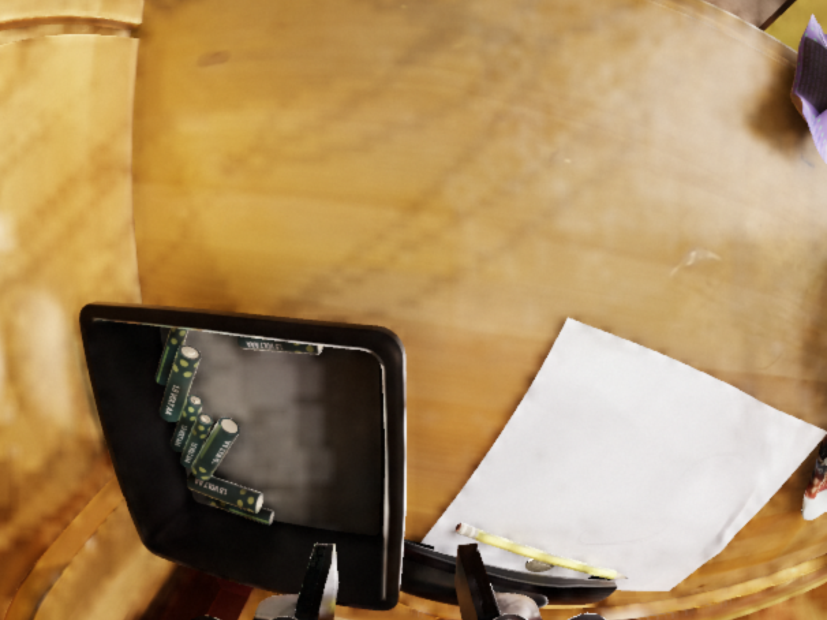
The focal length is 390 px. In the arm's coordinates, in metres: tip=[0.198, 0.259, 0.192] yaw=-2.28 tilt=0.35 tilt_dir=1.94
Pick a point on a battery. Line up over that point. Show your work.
Battery: at (180, 384)
Spot straight below the gripper: (424, 412)
Gap right in the image ~ -0.132 m
Gap up in the image ~ 0.014 m
Image right, in the arm's axes = (cos(yaw), sin(yaw)) = (cos(-2.28), sin(-2.28)) = (-0.651, -0.759)
Image up, in the arm's axes = (-sin(yaw), cos(yaw)) = (0.759, -0.651)
Move = gap right * image right + gap up * image up = -0.132 * (-0.651, -0.759) + 0.014 * (0.759, -0.651) = (0.097, 0.091) m
New position = tip + move = (0.198, 0.259) + (0.097, 0.091) = (0.295, 0.350) m
Distance to move = sqrt(0.097**2 + 0.091**2) = 0.133 m
Lined up before moving (within 0.02 m)? 0.133 >= 0.02, so no
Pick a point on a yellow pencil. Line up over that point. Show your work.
Yellow pencil: at (562, 560)
Spot straight below the gripper: (424, 412)
Gap right in the image ~ 0.114 m
Gap up in the image ~ -0.134 m
Image right, in the arm's axes = (cos(yaw), sin(yaw)) = (cos(-2.28), sin(-2.28)) = (-0.651, -0.759)
Image up, in the arm's axes = (-sin(yaw), cos(yaw)) = (0.759, -0.651)
Move = gap right * image right + gap up * image up = 0.114 * (-0.651, -0.759) + (-0.134) * (0.759, -0.651) = (-0.176, 0.001) m
New position = tip + move = (0.198, 0.259) + (-0.176, 0.001) = (0.022, 0.260) m
Distance to move = sqrt((-0.176)**2 + 0.001**2) = 0.176 m
Lined up before moving (within 0.02 m)? 0.176 >= 0.02, so no
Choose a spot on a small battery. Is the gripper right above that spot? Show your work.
Small battery: at (193, 447)
Spot straight below the gripper: (424, 412)
Gap right in the image ~ -0.134 m
Gap up in the image ~ -0.029 m
Image right, in the arm's axes = (cos(yaw), sin(yaw)) = (cos(-2.28), sin(-2.28)) = (-0.651, -0.759)
Image up, in the arm's axes = (-sin(yaw), cos(yaw)) = (0.759, -0.651)
Move = gap right * image right + gap up * image up = -0.134 * (-0.651, -0.759) + (-0.029) * (0.759, -0.651) = (0.065, 0.121) m
New position = tip + move = (0.198, 0.259) + (0.065, 0.121) = (0.263, 0.380) m
Distance to move = sqrt(0.065**2 + 0.121**2) = 0.137 m
Lined up (within 0.02 m)? 0.137 >= 0.02, so no
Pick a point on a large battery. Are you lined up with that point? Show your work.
Large battery: at (204, 469)
Spot straight below the gripper: (424, 412)
Gap right in the image ~ -0.126 m
Gap up in the image ~ -0.041 m
Image right, in the arm's axes = (cos(yaw), sin(yaw)) = (cos(-2.28), sin(-2.28)) = (-0.651, -0.759)
Image up, in the arm's axes = (-sin(yaw), cos(yaw)) = (0.759, -0.651)
Move = gap right * image right + gap up * image up = -0.126 * (-0.651, -0.759) + (-0.041) * (0.759, -0.651) = (0.051, 0.122) m
New position = tip + move = (0.198, 0.259) + (0.051, 0.122) = (0.249, 0.381) m
Distance to move = sqrt(0.051**2 + 0.122**2) = 0.132 m
Lined up (within 0.02 m)? 0.132 >= 0.02, so no
